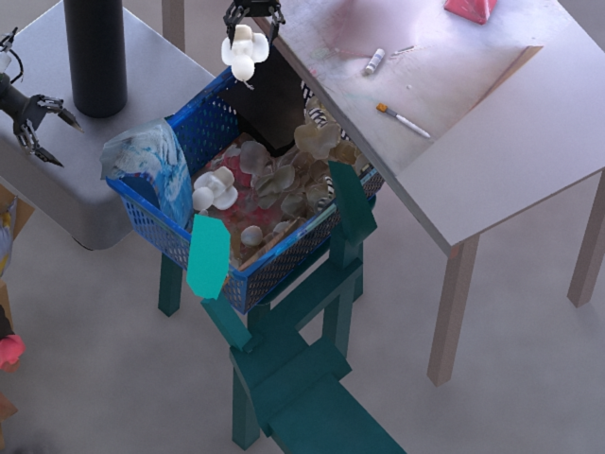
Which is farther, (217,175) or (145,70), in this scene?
(145,70)

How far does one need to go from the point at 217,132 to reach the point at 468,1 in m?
0.622

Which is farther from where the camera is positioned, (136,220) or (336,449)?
(136,220)

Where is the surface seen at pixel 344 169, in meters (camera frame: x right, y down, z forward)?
(0.084, -0.114, 3.876)

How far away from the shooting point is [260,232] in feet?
13.350

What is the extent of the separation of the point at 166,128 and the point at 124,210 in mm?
481

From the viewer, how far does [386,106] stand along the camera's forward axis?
3.994 metres

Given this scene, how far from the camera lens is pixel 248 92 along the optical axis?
424.9cm

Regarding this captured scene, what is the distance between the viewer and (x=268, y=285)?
4.087m

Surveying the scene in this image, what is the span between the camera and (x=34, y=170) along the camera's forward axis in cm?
450.9

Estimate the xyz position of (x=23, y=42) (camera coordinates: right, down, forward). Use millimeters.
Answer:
(-674, -446, 4675)

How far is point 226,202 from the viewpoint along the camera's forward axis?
422.0 centimetres

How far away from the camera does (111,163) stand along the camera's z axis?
13.255 ft

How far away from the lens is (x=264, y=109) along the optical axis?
4.286m

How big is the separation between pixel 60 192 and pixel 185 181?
18.29 inches

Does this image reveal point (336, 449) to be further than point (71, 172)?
No

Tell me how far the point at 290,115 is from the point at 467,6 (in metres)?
0.475

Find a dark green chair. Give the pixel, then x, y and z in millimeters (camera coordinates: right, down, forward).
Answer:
[306, 406], at (9, 365, 3951)
